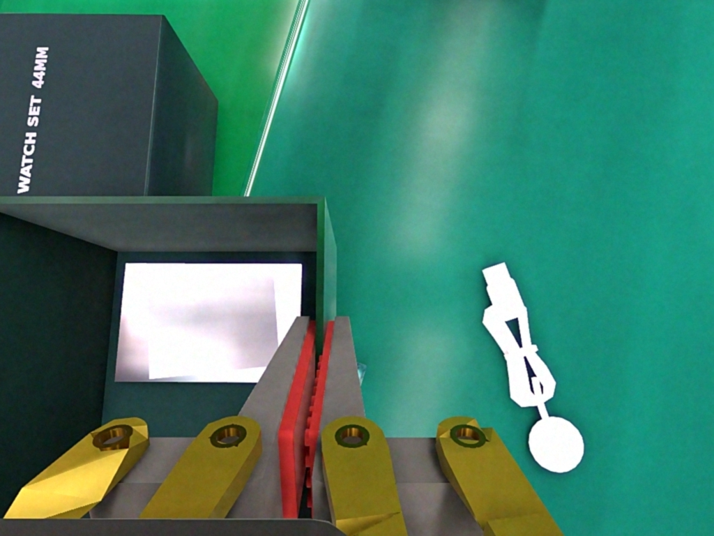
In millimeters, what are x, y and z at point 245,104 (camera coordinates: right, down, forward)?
(-74, -108, 264)

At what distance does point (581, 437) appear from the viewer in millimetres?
212

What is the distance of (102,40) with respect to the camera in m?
0.186

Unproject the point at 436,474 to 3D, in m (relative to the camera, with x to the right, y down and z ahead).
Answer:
(0.013, 0.034, 0.066)

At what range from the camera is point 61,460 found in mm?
62

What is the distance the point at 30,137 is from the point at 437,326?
0.221 meters

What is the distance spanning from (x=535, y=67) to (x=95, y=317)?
0.282 m

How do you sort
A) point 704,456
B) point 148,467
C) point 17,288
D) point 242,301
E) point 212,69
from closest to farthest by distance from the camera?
point 148,467, point 17,288, point 242,301, point 704,456, point 212,69

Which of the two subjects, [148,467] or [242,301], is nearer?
[148,467]

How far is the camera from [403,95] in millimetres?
249

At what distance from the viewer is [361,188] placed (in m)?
0.241

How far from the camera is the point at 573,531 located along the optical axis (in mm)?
214

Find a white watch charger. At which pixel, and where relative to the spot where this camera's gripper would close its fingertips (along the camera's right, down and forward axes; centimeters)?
(551,436), offset (11.6, 6.2, 8.1)

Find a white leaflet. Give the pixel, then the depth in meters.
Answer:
(138, 285), 0.184 meters

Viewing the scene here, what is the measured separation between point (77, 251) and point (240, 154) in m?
0.124

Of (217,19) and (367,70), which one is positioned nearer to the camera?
(367,70)

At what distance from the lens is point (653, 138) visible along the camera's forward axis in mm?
245

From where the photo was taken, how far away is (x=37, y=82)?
183 mm

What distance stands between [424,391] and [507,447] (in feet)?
0.176

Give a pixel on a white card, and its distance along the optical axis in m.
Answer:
(213, 343), 0.178 m
